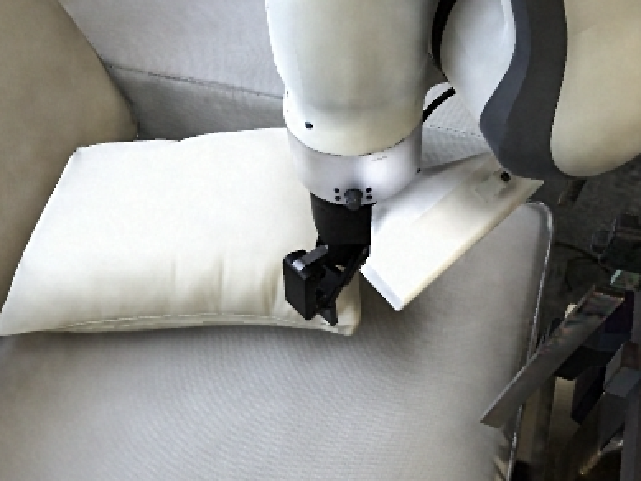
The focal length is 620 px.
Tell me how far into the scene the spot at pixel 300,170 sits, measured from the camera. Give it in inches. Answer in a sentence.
The camera sees the spot at pixel 300,170 at a depth of 16.0 inches.
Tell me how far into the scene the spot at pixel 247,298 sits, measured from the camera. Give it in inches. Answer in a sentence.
The camera sees the spot at pixel 247,298 at a depth of 25.0 inches.
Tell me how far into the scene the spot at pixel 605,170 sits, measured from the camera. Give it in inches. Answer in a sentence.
The camera sees the spot at pixel 605,170 at a depth of 12.1 inches.
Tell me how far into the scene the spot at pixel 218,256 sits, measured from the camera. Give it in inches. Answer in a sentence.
The camera sees the spot at pixel 218,256 at a depth of 25.0 inches.
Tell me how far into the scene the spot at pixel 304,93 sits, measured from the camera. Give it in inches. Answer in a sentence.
The camera sees the spot at pixel 304,93 at a depth of 13.5 inches.
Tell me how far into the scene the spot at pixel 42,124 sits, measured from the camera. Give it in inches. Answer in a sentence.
The camera sees the spot at pixel 42,124 at a depth of 31.4 inches.
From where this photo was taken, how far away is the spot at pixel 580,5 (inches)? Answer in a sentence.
The photo places the spot at pixel 580,5 at a depth of 9.6 inches.
